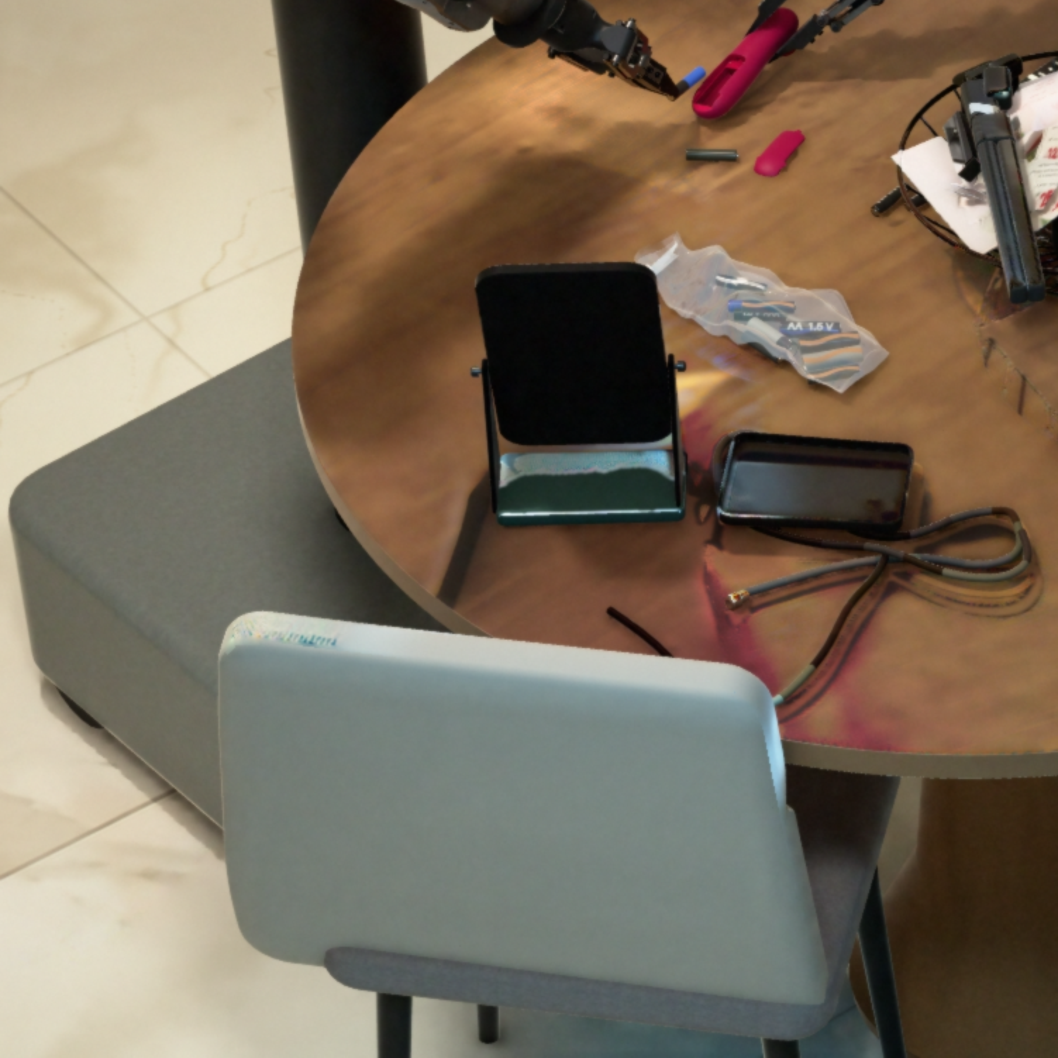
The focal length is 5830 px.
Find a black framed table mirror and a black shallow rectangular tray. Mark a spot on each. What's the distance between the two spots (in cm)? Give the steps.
Black framed table mirror: at (534, 321), depth ≈ 448.5 cm
Black shallow rectangular tray: at (800, 485), depth ≈ 461.7 cm
Gap across the image ≈ 24.2 cm
Depth gap = 461.7 - 448.5 = 13.2 cm
Distance = √(gap across the image² + depth gap²) = √(24.2² + 13.2²) = 27.6 cm
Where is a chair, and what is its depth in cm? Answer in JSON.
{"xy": [416, 752], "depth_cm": 442.8}
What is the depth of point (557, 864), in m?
4.54
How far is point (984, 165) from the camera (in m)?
4.74
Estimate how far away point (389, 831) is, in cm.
454.7
